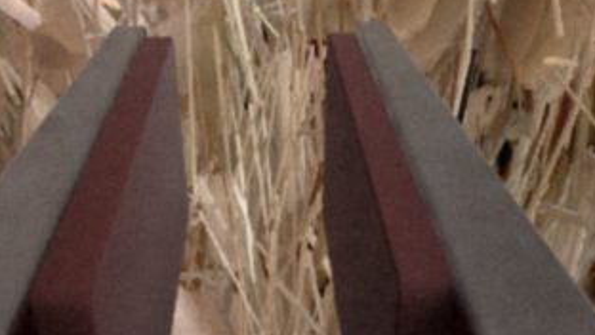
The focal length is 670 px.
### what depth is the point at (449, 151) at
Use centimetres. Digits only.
4.6

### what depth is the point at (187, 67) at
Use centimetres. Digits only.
11.8

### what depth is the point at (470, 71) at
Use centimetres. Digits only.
14.2

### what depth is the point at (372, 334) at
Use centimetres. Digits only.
4.4

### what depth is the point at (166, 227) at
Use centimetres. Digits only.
6.2

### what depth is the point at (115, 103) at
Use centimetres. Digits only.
5.5

